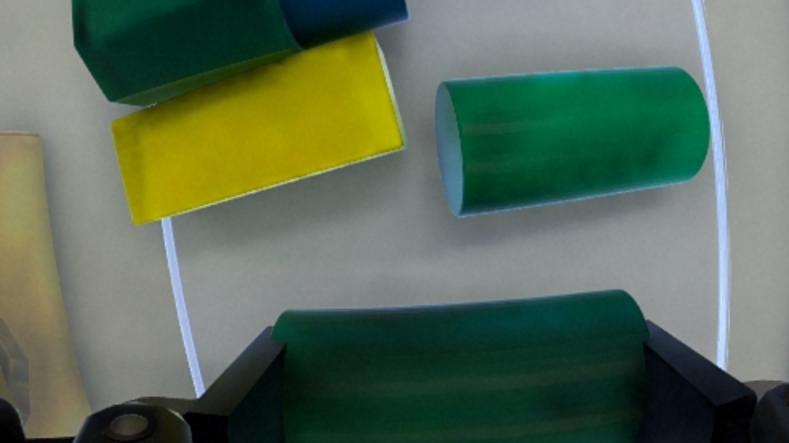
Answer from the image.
Where does the yellow bar located at (248, 149) sit laterally compared with the fingertips? Tell me briefly.
Best guess: 42mm to the left.
Where does the dark green block located at (165, 45) sit relative to the end effector, in its frame, along all three axes? Reply in plain English.
58mm to the left, 62mm up and 6mm forward to reach the dark green block located at (165, 45).
up or down, gripper frame, gripper line to the yellow bar located at (248, 149), how far
Tell me briefly.
Looks like 41mm up.
